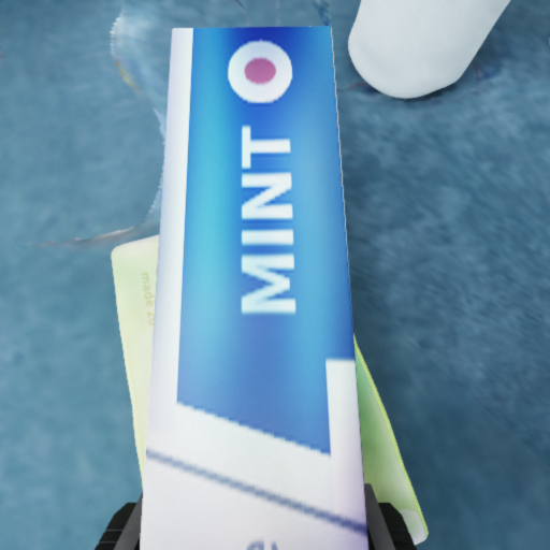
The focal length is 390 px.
Let me check the distance from the surface at 321,157 to the toothpaste box at pixel 242,113.
a: 0.6 cm
b: 5.7 cm
c: 1.3 cm
d: 2.7 cm
d
Estimate how far the surface at 466,44 lies from the surface at 1,243 in the physical scene.
a: 12.8 cm
b: 27.6 cm
b
Let me know the depth of the surface at 214,460.
a: 1.3 cm
b: 2.5 cm
c: 4.9 cm
d: 9.4 cm
d
Would you say the toothpaste box at pixel 242,113 sits under 30 cm away from the camera?
a: No
b: Yes
b
which is deeper the surface at 71,233 or the surface at 321,157
a: the surface at 71,233
b: the surface at 321,157
a
is the surface at 466,44 nearer to camera compared to the surface at 120,41
a: Yes
b: No
a
